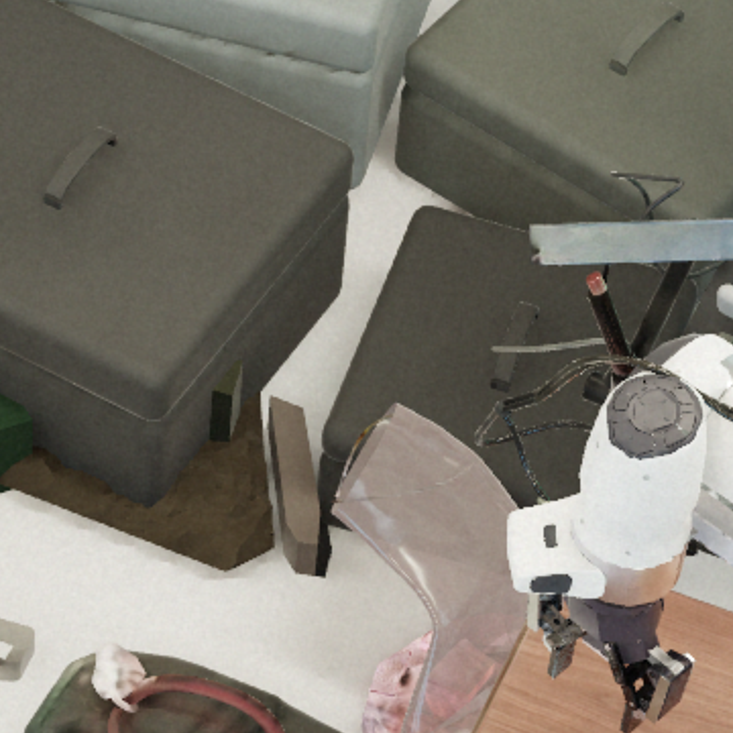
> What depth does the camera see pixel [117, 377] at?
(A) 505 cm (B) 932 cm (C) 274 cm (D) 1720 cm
A
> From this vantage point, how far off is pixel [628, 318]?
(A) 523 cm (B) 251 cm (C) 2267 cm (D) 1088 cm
A
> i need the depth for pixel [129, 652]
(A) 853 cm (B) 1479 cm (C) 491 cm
C
